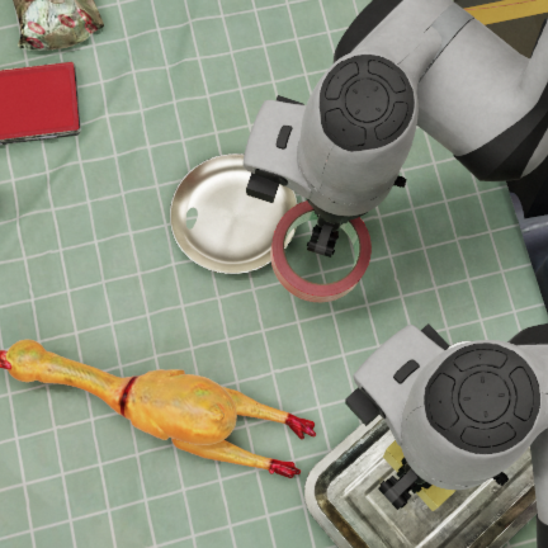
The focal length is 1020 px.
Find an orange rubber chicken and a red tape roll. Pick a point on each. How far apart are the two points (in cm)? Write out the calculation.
Orange rubber chicken: pixel (201, 434), depth ~ 100.0 cm
Red tape roll: pixel (312, 289), depth ~ 102.2 cm
Offset in the image plane ~ 17.8 cm
Depth offset = 102.2 - 100.0 = 2.2 cm
Distance = sqrt(offset in the image plane**2 + depth offset**2) = sqrt(17.8**2 + 2.2**2) = 17.9 cm
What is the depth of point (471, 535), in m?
1.045
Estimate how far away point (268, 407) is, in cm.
105.8
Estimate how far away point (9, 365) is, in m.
1.021
